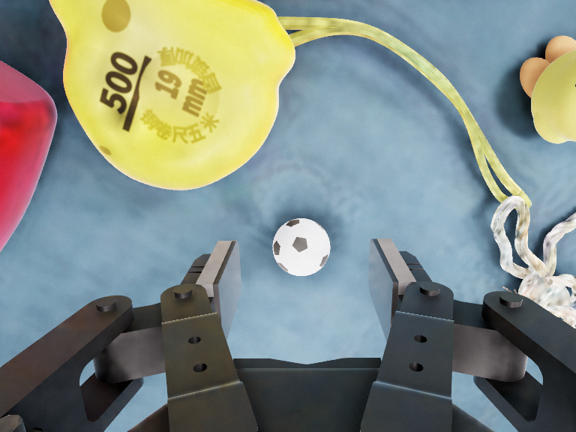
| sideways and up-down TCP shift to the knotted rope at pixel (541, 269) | right by 0.097 meters and down by 0.009 meters |
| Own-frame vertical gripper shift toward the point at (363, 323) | down |
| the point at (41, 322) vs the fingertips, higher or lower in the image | lower |
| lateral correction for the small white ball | left by 0.004 meters |
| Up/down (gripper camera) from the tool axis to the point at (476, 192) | up |
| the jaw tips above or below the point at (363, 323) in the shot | above |
